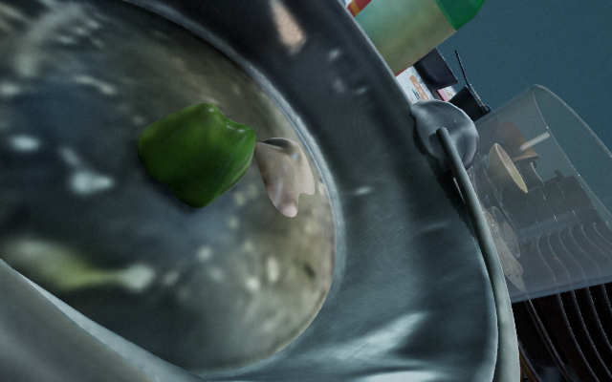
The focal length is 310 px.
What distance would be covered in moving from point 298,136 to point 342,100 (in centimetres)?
3.1

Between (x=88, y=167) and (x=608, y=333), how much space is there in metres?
0.395

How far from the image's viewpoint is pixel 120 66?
0.343 feet

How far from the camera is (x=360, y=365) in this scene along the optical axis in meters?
0.071

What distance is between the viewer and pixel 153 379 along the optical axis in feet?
0.058

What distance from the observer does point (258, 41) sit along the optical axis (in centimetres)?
15.7

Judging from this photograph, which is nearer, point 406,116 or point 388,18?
point 406,116

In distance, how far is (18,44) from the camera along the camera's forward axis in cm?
8.3

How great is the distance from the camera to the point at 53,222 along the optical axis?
6.8cm

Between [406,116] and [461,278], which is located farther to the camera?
[406,116]

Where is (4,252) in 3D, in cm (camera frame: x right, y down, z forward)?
(-5.9, 1.2, 6.0)

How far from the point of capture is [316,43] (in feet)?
0.522

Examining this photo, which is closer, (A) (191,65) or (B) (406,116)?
(A) (191,65)

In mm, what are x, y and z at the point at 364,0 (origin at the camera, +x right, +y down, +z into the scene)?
(78, -255, 411)

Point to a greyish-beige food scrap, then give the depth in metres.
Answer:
(284, 162), 0.137 metres

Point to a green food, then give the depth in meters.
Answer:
[205, 145], 0.095 meters

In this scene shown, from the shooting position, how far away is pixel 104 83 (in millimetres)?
96

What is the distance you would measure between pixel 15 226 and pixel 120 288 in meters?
0.024

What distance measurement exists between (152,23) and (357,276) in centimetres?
13.5
